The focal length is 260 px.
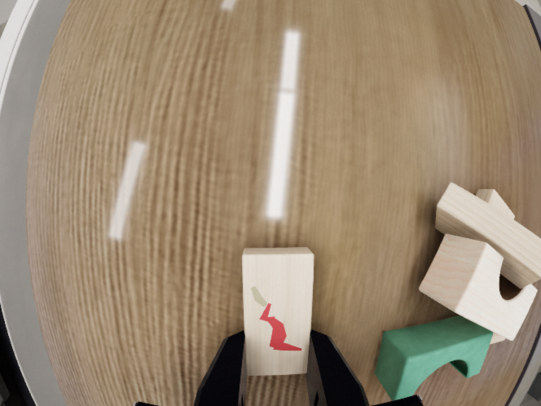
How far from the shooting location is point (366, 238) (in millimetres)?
114

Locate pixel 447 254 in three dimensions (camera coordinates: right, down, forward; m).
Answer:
(0.076, 0.022, 0.092)

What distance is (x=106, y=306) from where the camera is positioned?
0.363ft

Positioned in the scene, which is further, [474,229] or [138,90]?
[138,90]

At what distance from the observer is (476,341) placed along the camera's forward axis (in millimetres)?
88

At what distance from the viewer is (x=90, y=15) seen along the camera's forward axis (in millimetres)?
105

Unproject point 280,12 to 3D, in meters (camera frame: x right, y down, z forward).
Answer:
(0.006, -0.098, 0.110)

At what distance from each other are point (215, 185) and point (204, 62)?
6.0 centimetres

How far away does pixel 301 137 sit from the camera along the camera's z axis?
0.366 ft

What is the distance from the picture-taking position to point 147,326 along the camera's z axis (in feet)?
0.366

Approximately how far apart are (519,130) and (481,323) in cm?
13.8

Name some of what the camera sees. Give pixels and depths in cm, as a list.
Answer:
- green arch block [468,338]: 9.0 cm
- natural wooden arch block [487,304]: 7.3 cm
- natural rectangle block [276,302]: 9.7 cm

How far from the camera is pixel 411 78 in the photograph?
11.3 centimetres

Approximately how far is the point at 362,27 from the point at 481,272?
0.423ft

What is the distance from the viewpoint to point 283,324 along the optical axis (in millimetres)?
98

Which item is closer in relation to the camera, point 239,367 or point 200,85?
point 239,367

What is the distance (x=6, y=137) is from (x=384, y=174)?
234 mm

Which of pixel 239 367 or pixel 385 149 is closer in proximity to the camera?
pixel 239 367
